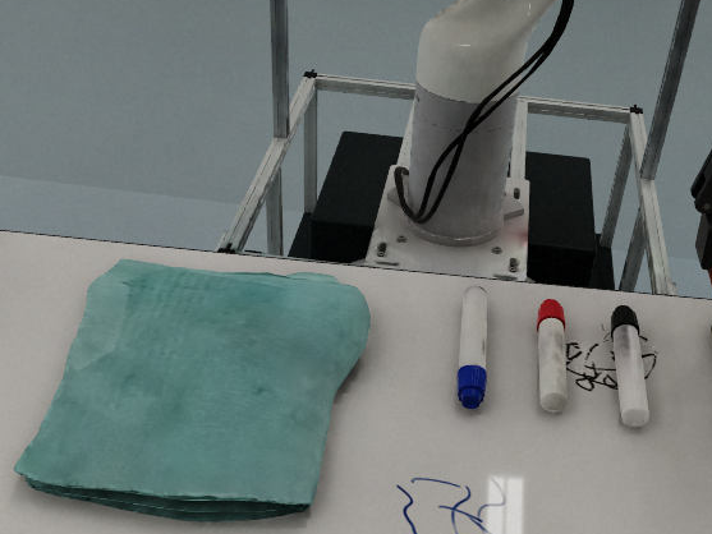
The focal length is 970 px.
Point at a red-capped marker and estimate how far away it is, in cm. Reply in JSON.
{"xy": [556, 403], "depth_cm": 65.1}
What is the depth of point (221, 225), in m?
2.223
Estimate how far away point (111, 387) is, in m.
0.611
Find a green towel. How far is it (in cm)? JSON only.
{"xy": [242, 429], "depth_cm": 57.9}
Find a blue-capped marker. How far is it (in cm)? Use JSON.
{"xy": [474, 355], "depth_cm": 66.5}
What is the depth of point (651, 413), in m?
0.663
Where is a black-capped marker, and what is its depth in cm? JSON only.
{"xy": [629, 337], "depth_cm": 69.3}
